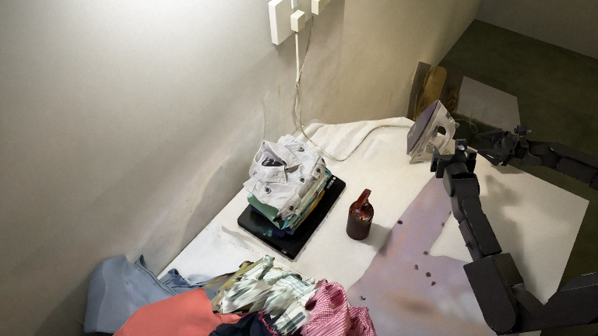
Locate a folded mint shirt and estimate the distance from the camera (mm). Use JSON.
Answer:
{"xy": [279, 223], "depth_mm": 1180}

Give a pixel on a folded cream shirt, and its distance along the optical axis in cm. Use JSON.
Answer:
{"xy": [311, 190], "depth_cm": 120.7}

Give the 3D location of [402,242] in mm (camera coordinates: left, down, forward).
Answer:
(-308, 222, 1254)

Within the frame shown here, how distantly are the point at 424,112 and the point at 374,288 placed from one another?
57.0 cm

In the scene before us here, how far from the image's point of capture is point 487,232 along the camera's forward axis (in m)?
1.033

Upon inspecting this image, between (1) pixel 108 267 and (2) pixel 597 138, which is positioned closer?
(1) pixel 108 267

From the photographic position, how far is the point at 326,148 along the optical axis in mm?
1485

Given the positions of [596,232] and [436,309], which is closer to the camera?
[436,309]

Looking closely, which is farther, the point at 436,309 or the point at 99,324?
the point at 436,309

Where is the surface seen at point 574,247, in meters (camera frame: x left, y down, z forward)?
(-1.367, 0.396, 2.086)

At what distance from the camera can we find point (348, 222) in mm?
1231

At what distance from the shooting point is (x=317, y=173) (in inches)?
47.62

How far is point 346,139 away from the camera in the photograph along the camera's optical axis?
151.1 centimetres

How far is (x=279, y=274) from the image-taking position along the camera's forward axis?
3.206 ft

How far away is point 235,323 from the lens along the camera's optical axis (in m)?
0.834

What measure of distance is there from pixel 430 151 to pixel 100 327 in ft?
3.528

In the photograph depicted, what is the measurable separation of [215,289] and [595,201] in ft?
7.021

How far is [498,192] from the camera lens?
1356 millimetres

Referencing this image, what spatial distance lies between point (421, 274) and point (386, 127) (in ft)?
1.885

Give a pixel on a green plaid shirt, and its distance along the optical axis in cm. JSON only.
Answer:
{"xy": [290, 292], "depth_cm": 88.5}
